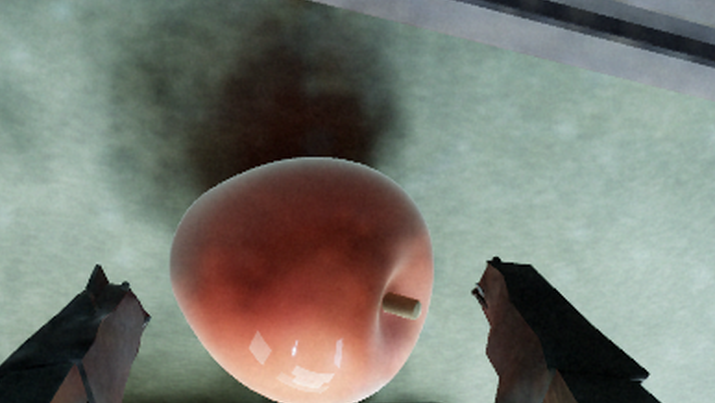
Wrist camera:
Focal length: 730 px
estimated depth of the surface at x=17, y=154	156 millimetres
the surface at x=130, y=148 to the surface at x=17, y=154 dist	25 millimetres
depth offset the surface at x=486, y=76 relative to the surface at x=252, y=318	26 millimetres
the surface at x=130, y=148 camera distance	158 millimetres
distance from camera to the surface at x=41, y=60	142 millimetres
